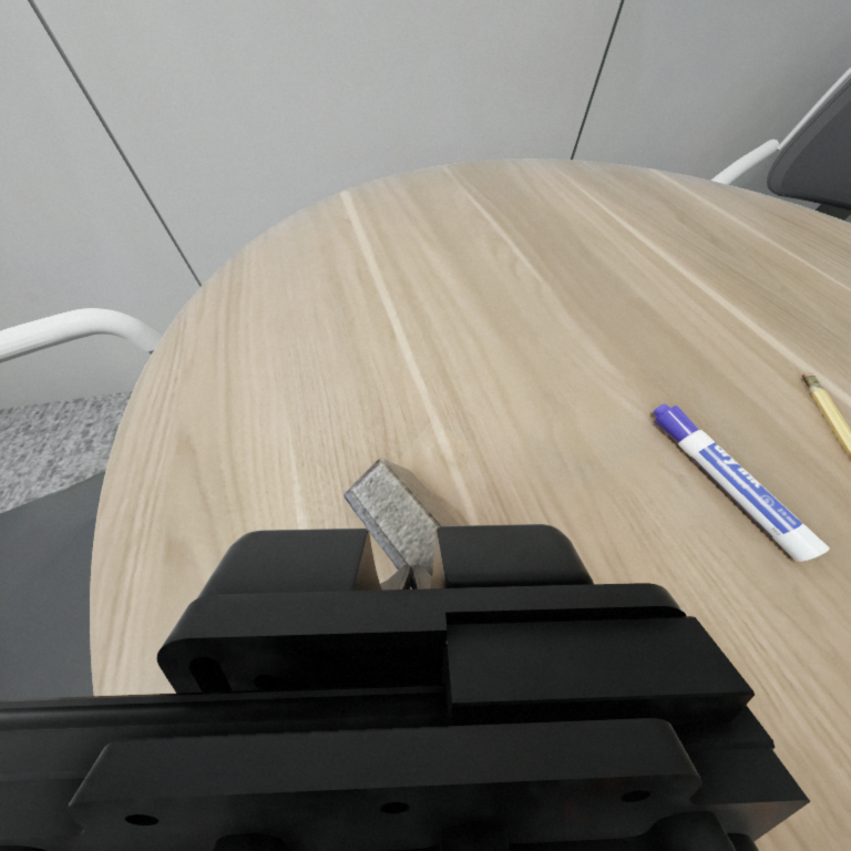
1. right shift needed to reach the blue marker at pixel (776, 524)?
yep
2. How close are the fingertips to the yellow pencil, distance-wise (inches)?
15
